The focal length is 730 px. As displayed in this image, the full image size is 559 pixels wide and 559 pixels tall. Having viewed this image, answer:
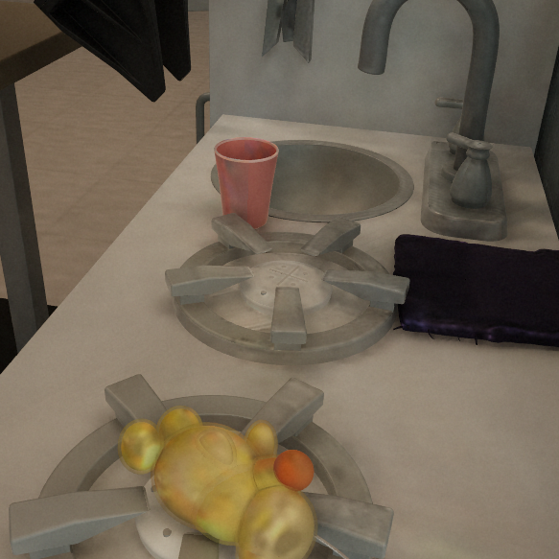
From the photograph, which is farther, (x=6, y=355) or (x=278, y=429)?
(x=6, y=355)

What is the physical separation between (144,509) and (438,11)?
0.511m

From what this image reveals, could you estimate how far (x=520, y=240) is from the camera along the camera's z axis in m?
0.507

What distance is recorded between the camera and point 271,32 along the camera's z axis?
2.121ft

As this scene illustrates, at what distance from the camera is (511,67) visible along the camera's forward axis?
63.5 centimetres

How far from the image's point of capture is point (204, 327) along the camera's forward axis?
0.386m

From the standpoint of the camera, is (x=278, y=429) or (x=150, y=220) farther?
(x=150, y=220)

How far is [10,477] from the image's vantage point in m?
0.305

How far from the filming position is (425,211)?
20.51 inches

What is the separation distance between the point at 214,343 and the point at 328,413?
75 mm

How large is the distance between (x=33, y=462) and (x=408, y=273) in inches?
9.51

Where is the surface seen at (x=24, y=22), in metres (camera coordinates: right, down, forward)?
(-0.210, -0.212, 0.599)

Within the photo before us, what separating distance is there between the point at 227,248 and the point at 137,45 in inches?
5.27

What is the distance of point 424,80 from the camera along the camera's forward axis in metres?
0.655

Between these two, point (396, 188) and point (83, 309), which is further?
point (396, 188)

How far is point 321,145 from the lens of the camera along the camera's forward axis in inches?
25.43

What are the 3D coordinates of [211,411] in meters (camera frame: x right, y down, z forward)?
(-0.031, 0.060, 0.330)
